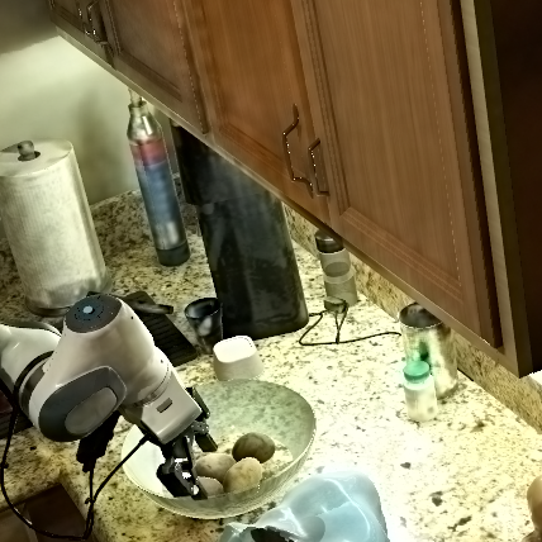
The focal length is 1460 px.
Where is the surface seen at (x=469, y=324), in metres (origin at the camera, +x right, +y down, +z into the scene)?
(0.209, 0.057, 1.536)

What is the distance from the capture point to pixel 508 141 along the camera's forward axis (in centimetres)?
139.5

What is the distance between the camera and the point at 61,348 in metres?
1.753

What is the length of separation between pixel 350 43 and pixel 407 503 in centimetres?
80.9

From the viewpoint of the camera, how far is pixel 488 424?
2243 mm

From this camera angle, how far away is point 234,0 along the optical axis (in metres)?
1.832

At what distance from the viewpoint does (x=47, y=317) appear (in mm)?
2779

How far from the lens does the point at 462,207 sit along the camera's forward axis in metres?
1.447

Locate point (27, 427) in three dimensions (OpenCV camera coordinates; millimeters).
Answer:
(-409, 262, 2461)

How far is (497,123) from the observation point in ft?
4.532

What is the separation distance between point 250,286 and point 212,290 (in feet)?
0.809

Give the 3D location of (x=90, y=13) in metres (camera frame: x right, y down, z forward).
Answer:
(-0.291, -0.416, 2.337)

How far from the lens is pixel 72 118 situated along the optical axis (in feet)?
9.290

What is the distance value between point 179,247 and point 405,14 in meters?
1.468

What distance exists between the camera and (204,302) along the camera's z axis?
100.84 inches
